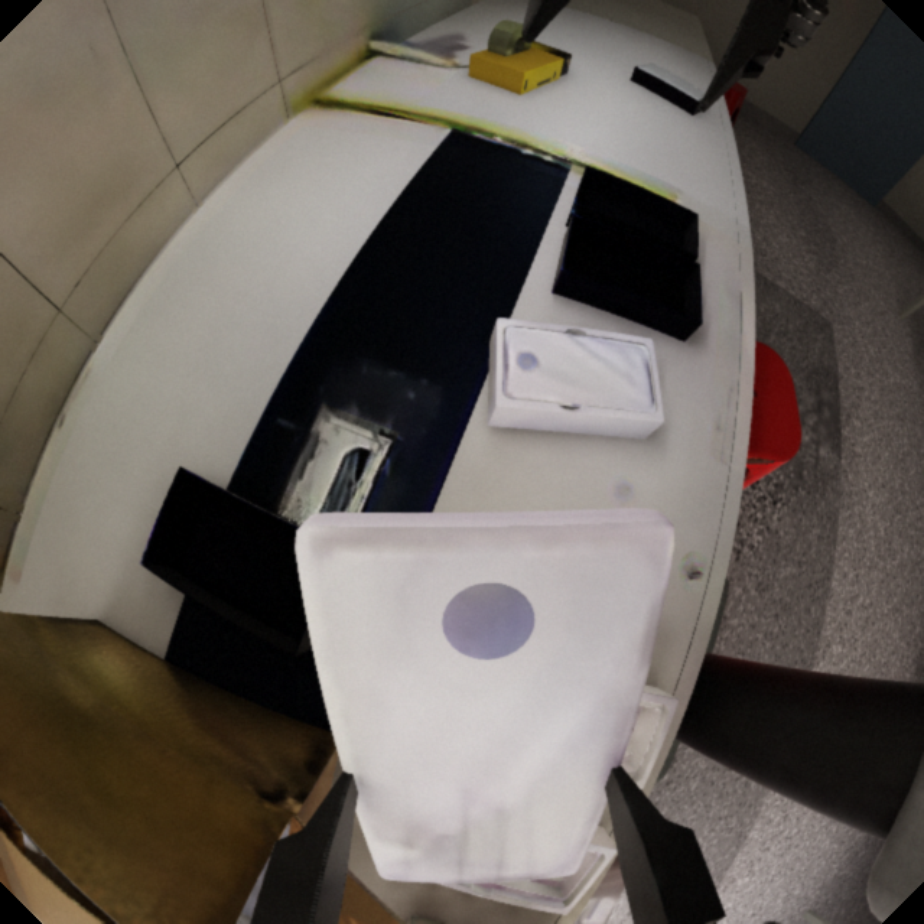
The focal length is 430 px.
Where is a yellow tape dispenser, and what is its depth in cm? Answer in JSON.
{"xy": [514, 59], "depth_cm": 57.5}
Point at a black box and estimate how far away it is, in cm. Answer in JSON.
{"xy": [620, 282], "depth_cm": 48.3}
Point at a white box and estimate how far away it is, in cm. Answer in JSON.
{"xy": [560, 417], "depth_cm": 39.2}
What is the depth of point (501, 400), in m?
0.38
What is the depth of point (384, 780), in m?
0.09
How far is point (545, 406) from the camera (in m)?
0.38
